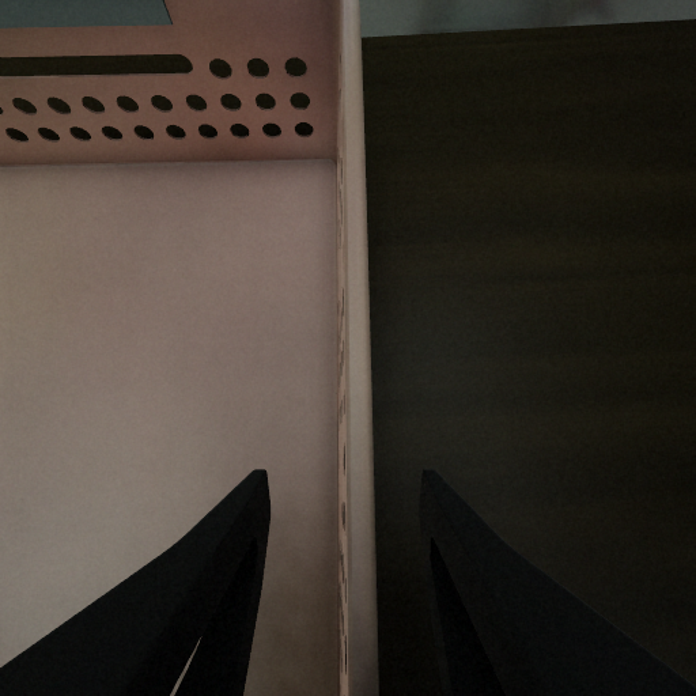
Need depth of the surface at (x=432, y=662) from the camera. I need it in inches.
Its depth is about 6.4 inches.

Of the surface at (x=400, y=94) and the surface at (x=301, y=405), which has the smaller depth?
The surface at (x=301, y=405), by the look of it.

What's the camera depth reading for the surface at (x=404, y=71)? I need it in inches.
9.4 inches.

